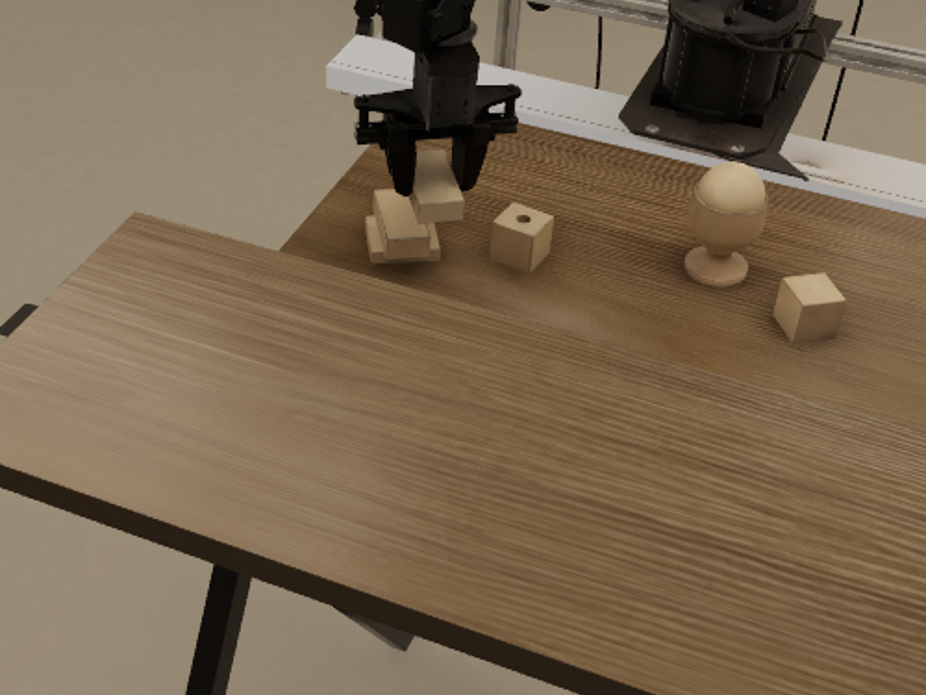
The wooden cube @ (823,308) has a width of 4.5 centimeters.
The distance from the camera to the wooden egg @ (741,195) is 97.5 centimeters.
